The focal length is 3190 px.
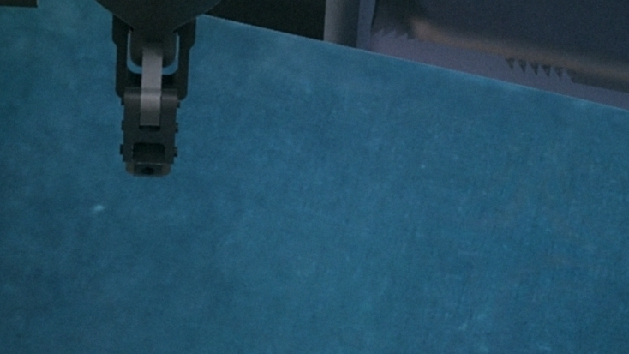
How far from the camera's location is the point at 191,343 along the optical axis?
70.73 inches

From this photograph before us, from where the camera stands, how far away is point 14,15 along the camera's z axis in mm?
1905

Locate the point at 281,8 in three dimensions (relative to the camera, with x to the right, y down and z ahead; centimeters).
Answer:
(-2.1, -10.6, 199.8)

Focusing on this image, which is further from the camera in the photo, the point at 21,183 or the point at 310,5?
the point at 310,5

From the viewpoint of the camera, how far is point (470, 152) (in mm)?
1867

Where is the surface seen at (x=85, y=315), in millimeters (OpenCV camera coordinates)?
(-130, 79, 1803)

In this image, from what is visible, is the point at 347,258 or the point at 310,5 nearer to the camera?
the point at 347,258

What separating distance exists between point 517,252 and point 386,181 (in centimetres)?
8.8

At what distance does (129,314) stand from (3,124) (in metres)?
0.147

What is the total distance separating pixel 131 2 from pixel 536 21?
25.48 inches

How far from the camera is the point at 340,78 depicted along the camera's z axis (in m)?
1.890

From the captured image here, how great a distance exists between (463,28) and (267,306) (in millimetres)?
335

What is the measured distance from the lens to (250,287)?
5.958 feet

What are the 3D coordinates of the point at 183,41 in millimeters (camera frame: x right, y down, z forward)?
(-61, -63, 1490)

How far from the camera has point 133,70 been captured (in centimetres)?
188.8

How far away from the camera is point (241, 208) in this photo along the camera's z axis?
1.842m

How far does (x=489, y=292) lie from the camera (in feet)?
5.970

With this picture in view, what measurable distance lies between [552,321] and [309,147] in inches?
7.03

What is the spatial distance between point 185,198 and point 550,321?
223 mm

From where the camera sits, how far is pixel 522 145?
6.138 ft
